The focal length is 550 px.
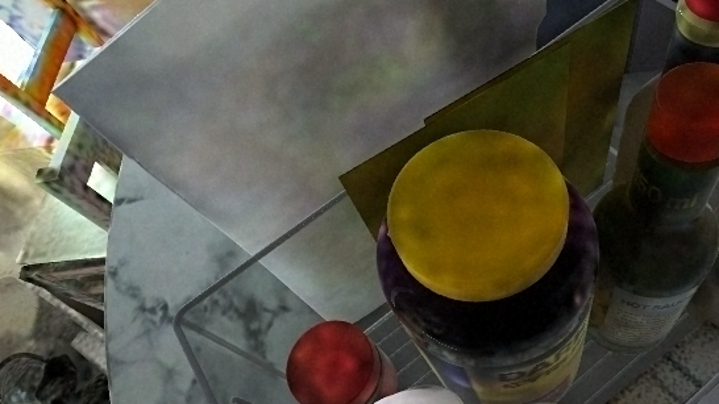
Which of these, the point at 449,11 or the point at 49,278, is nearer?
the point at 449,11

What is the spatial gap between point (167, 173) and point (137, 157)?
1.1cm

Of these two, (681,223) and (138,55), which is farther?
(681,223)

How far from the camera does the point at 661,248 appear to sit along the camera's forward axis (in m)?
0.18

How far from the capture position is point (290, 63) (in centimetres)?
17.8

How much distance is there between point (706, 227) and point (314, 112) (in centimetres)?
14.6

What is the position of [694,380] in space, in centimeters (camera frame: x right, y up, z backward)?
(15.9, -8.5, -24.4)

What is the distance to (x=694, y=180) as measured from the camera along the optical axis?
0.15 m

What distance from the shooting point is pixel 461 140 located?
178mm

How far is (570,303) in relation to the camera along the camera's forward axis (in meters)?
0.17

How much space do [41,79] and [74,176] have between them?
443 mm

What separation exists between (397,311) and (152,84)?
102 millimetres

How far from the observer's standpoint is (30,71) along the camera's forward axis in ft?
3.73

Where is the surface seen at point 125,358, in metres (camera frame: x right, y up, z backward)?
(-0.149, -0.101, -0.367)

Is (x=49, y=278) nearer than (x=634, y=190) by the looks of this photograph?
No

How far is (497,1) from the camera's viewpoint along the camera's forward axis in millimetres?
209

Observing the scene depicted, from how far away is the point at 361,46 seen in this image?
188mm
